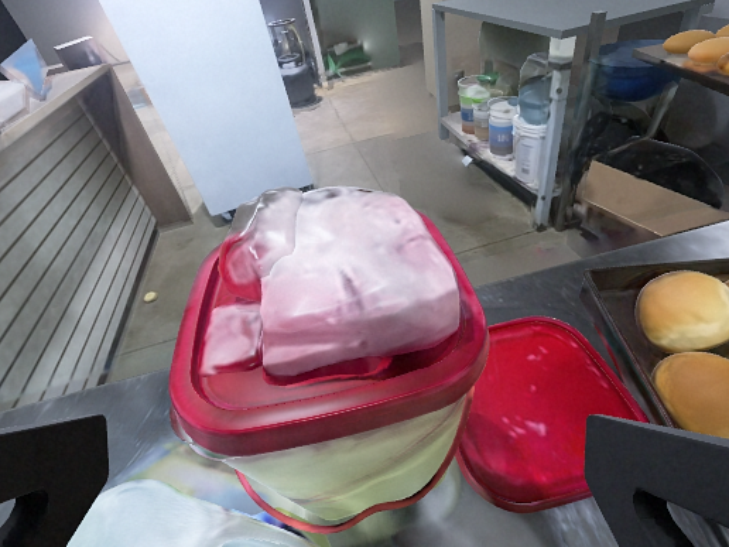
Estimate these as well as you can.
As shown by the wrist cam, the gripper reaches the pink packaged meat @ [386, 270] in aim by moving up.
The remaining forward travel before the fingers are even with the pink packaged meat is 12 cm.
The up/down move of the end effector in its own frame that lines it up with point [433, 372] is 3 cm down.
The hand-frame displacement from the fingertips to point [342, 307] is 1 cm left, 0 cm up and 11 cm forward.
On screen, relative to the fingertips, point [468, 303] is higher.
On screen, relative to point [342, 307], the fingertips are lower.
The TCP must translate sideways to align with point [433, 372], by 3 cm right.
